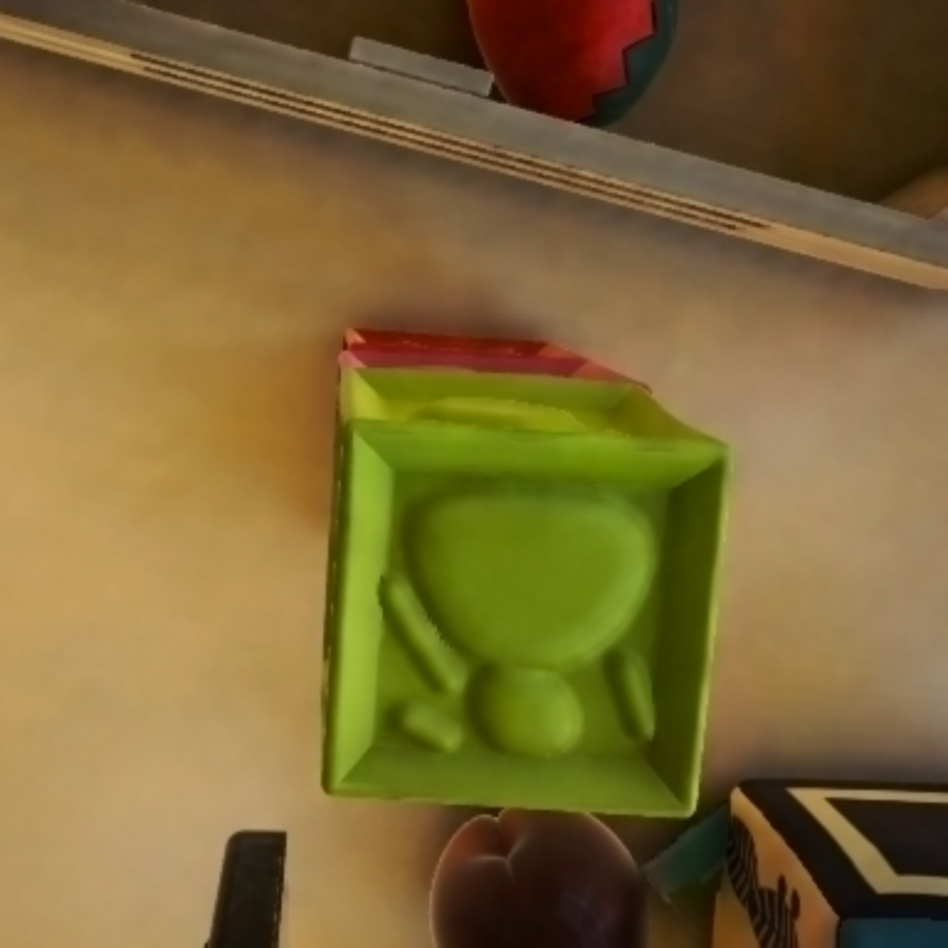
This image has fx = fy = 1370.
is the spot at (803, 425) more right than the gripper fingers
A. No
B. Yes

B

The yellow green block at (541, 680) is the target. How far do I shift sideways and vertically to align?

0.1 inches left, 0.5 inches up

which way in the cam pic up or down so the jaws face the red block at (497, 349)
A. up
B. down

A

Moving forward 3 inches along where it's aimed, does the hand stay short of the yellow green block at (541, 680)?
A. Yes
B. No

B

